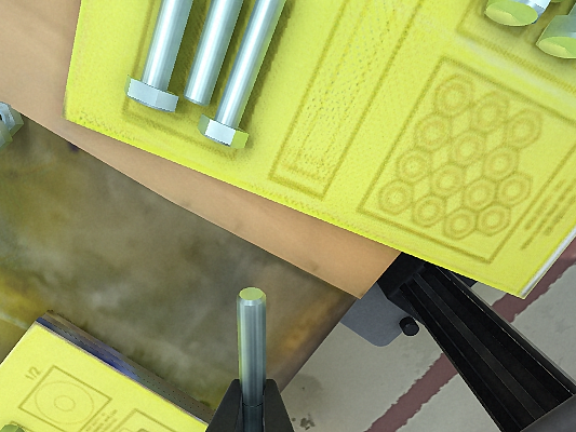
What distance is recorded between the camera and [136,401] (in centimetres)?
16.1

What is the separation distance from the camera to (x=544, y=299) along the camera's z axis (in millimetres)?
1082

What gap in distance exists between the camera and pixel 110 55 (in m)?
0.107

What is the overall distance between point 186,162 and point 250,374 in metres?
0.082

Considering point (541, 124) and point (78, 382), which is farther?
point (78, 382)

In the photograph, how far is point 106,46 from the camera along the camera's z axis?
106mm

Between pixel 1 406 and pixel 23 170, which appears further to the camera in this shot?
pixel 1 406

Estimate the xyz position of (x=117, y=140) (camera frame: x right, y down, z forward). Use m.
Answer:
(-0.070, -0.031, 0.121)

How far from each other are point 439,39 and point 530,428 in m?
0.331

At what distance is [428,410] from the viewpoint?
1.229m

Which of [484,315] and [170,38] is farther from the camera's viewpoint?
[484,315]

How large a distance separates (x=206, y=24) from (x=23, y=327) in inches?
6.87

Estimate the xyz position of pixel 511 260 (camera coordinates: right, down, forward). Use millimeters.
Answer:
(102, 21, 149)

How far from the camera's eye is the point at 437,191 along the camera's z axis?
0.135 metres

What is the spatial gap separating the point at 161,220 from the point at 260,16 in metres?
0.092

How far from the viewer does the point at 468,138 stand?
5.05 inches

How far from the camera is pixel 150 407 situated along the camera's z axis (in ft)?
0.536
